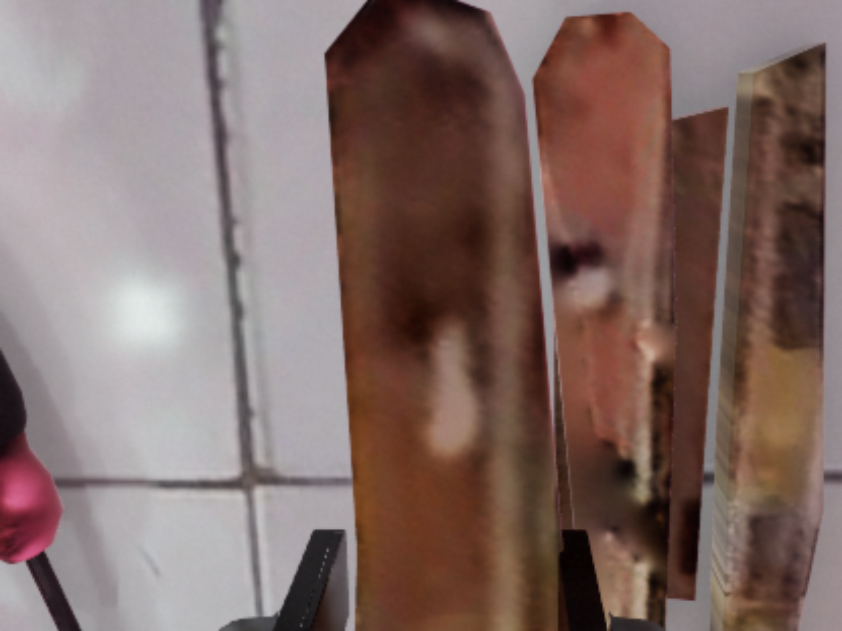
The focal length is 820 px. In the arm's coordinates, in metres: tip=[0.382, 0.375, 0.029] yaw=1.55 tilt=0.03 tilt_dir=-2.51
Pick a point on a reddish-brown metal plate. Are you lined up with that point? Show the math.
Reddish-brown metal plate: at (609, 232)
Going straight down, the gripper lands at: (474, 389)
Error right in the image ~ 0.043 m
Error up in the image ~ 0.060 m
Image right, in the arm's axes = (cos(yaw), sin(yaw)) = (cos(1.55), sin(1.55)) = (0.021, 1.000)
Image up, in the arm's axes = (-sin(yaw), cos(yaw)) = (-1.000, 0.021)
Move = error right * image right + error up * image up = 0.043 * (0.021, 1.000) + 0.060 * (-1.000, 0.021) = (-0.059, 0.044) m
Goal = tip + move = (0.382, 0.375) + (-0.059, 0.044) = (0.323, 0.419) m
Distance to move = sqrt((-0.059)**2 + 0.044**2) = 0.074 m
Lined up (within 0.02 m)? 0.074 >= 0.02, so no
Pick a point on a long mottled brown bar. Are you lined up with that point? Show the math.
Long mottled brown bar: at (767, 345)
Going straight down, the gripper lands at: (474, 389)
Error right in the image ~ 0.095 m
Error up in the image ~ 0.023 m
Image right, in the arm's axes = (cos(yaw), sin(yaw)) = (cos(1.55), sin(1.55)) = (0.021, 1.000)
Image up, in the arm's axes = (-sin(yaw), cos(yaw)) = (-1.000, 0.021)
Move = error right * image right + error up * image up = 0.095 * (0.021, 1.000) + 0.023 * (-1.000, 0.021) = (-0.021, 0.095) m
Goal = tip + move = (0.382, 0.375) + (-0.021, 0.095) = (0.361, 0.470) m
Distance to move = sqrt((-0.021)**2 + 0.095**2) = 0.097 m
Lined up (within 0.02 m)? 0.097 >= 0.02, so no
